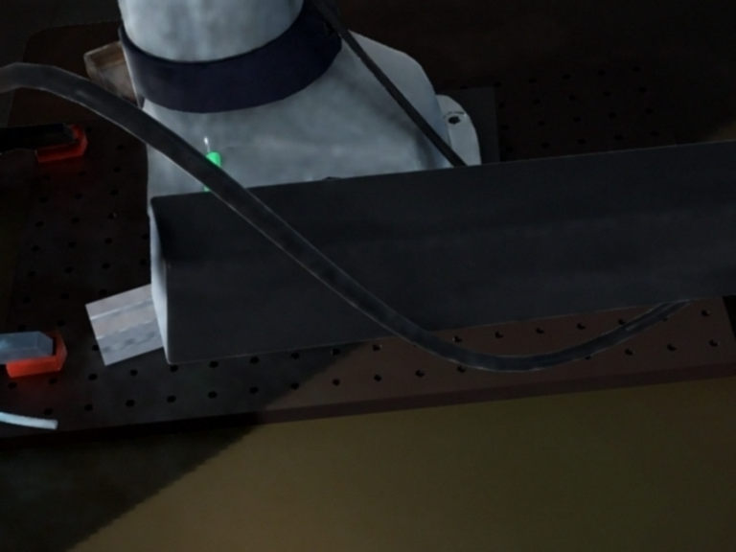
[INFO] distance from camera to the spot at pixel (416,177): 0.424 m
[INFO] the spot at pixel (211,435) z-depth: 0.940 m
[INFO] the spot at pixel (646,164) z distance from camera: 0.437 m
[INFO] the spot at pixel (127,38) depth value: 0.932 m
